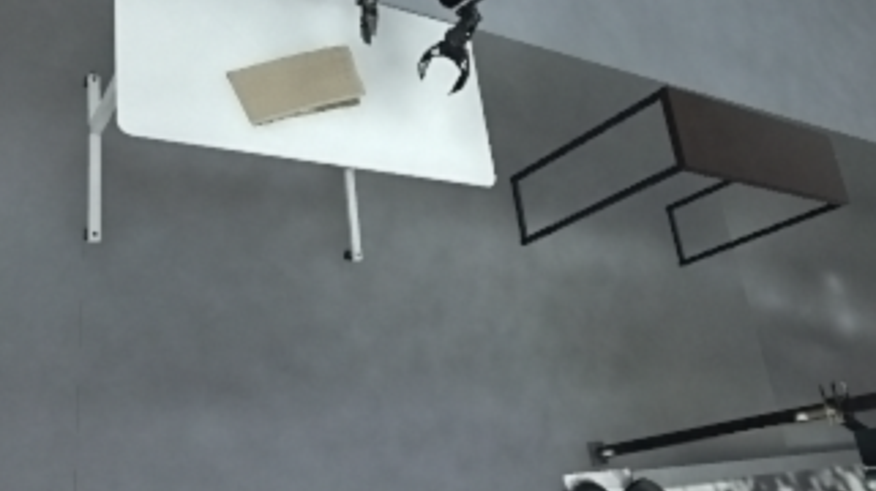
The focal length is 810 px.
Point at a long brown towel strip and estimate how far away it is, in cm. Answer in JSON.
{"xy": [304, 91], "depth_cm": 228.9}
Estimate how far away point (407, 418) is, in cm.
306.9
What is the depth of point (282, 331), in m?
2.91
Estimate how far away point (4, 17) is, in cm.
275.7
